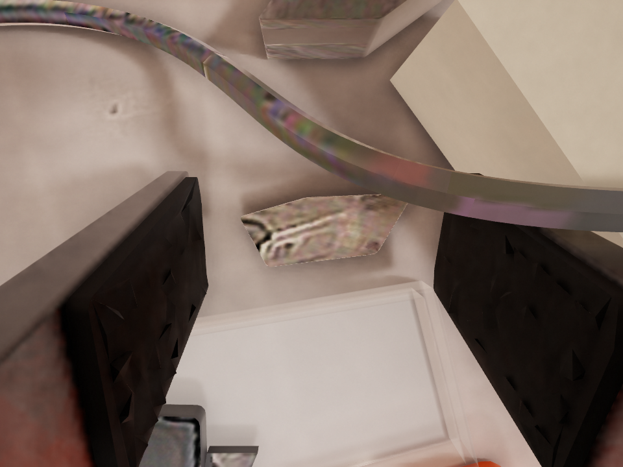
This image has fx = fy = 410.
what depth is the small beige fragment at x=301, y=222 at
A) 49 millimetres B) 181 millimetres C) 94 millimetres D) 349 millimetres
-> C
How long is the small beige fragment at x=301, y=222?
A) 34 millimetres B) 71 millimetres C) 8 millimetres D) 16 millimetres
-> A
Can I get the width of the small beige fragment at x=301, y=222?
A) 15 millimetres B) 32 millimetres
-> A
